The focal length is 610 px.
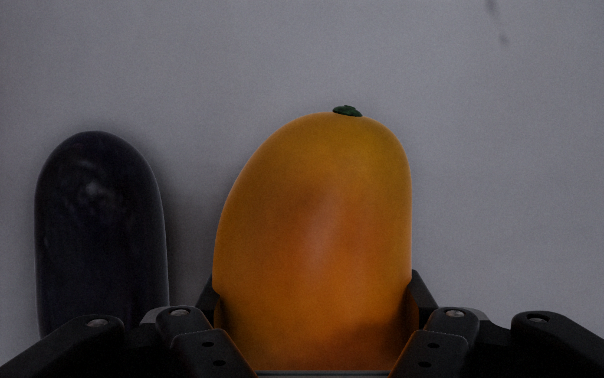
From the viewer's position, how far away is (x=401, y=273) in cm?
17.5

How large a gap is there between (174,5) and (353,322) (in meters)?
0.13

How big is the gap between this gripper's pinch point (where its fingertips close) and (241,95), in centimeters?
8.1

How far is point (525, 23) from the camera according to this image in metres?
0.23

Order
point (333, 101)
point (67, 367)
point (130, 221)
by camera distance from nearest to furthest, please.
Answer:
point (67, 367), point (130, 221), point (333, 101)

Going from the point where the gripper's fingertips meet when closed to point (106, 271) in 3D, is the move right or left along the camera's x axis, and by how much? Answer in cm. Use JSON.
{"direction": "left", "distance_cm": 6.9}

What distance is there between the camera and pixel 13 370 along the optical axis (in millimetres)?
121

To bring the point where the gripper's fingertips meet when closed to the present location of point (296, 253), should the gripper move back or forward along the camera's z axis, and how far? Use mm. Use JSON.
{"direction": "back", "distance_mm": 40}

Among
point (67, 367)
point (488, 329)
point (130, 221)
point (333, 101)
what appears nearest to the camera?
point (67, 367)

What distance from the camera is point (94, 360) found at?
0.463 feet

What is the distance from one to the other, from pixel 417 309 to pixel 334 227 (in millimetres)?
31

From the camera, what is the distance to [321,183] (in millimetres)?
164

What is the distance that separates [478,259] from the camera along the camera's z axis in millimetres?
242

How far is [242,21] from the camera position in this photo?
0.23 m

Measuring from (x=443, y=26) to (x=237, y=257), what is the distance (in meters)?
0.12

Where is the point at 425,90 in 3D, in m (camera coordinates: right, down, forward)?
(0.046, -0.037, 0.230)

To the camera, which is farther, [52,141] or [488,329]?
[52,141]

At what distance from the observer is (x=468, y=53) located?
228 mm

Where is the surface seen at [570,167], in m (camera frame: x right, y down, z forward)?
(0.103, -0.008, 0.235)

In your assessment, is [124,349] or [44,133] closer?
[124,349]

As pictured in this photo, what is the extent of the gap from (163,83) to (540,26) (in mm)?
141

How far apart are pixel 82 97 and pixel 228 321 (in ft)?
0.37

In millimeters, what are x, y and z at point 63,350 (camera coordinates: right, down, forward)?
(-50, 34, 130)

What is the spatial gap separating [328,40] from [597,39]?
100 millimetres

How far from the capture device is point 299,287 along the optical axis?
161 mm

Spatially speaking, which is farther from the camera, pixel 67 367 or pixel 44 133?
pixel 44 133

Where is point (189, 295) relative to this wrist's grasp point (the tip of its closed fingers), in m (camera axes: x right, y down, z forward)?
(-0.049, 0.007, 0.042)
